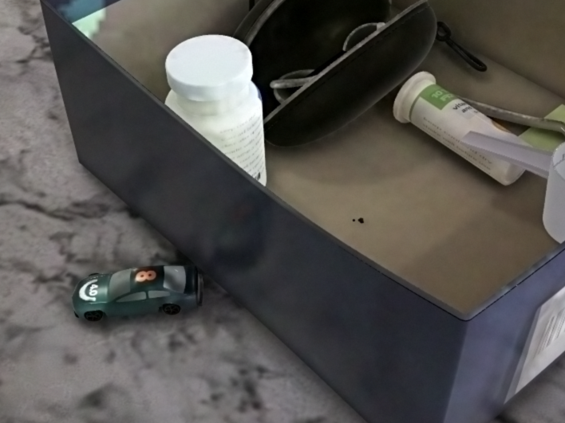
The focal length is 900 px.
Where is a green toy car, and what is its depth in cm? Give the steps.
Pixel: (187, 291)
Endpoints: (71, 298), (203, 286)
Span in the image = sqrt((203 - 71)**2 + (298 - 286)**2) = 133 px
Real span ~ 7.1 cm
Depth = focal length * real span / span in the image = 900 * 7.1 / 133 = 48.0 cm
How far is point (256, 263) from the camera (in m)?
0.441
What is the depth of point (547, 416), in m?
0.439
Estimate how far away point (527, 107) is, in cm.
59.6
